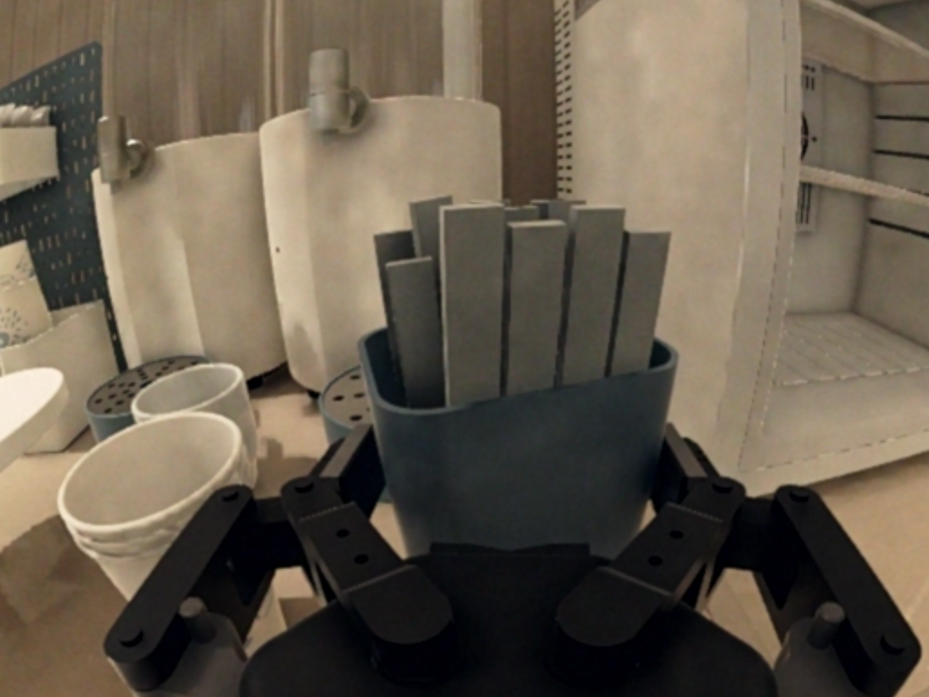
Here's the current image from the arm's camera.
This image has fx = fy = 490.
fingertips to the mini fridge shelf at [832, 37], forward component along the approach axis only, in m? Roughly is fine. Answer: roughly 0.21 meters
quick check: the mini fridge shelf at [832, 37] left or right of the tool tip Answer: right
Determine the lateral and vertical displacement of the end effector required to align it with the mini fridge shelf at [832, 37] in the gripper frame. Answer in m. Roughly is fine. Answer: right: 0.25 meters; up: 0.25 meters
